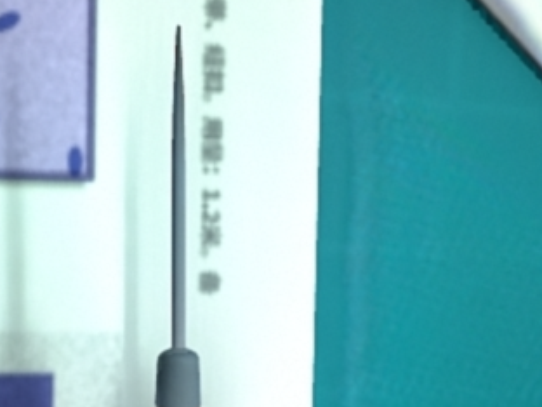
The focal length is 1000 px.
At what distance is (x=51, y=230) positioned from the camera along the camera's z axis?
0.518 feet

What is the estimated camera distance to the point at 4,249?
0.510 ft

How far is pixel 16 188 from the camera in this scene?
156 mm

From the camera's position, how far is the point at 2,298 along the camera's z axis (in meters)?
0.155

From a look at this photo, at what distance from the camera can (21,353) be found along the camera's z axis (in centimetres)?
15.6

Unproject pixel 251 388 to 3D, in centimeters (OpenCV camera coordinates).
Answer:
(-0.3, 3.1, 16.8)

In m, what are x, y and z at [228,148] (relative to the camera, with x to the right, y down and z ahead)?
(-0.007, -0.009, 0.168)

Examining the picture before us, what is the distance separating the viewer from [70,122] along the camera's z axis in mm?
160

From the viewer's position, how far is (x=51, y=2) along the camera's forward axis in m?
0.159

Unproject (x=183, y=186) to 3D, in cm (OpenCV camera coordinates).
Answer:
(-1.2, -0.2, 14.0)

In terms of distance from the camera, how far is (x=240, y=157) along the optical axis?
0.553 feet

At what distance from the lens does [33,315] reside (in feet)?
0.514
